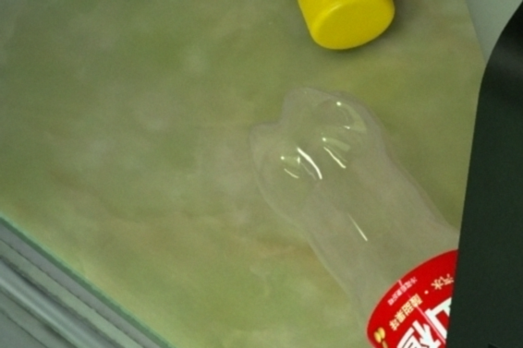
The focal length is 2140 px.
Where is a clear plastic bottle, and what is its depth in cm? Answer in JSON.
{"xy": [386, 267], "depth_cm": 85.6}
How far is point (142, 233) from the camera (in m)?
0.953
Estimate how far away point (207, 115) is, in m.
0.981
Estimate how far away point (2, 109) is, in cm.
100.2
